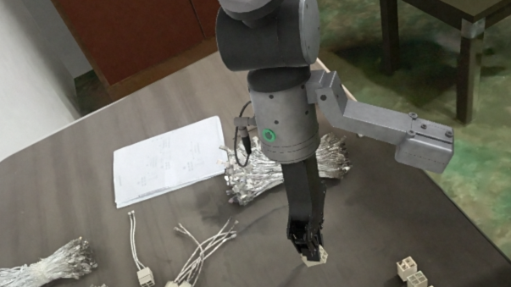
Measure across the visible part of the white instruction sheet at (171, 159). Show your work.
Physical size: about 20.9 cm
Opposite edges: (113, 180), (224, 142)
Size in the image = sqrt((224 - 113)^2 + (180 - 142)^2) = 117 px
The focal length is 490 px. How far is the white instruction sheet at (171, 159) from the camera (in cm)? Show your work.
Distance = focal length * physical size / size in the image = 490 * 20.9 / 117 = 87.5 cm
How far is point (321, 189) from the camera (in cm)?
53.6
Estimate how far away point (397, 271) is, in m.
0.593
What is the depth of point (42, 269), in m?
0.756
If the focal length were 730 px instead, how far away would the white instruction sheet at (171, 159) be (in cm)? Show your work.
Distance = focal length * physical size / size in the image = 730 * 20.9 / 117 = 130.4 cm
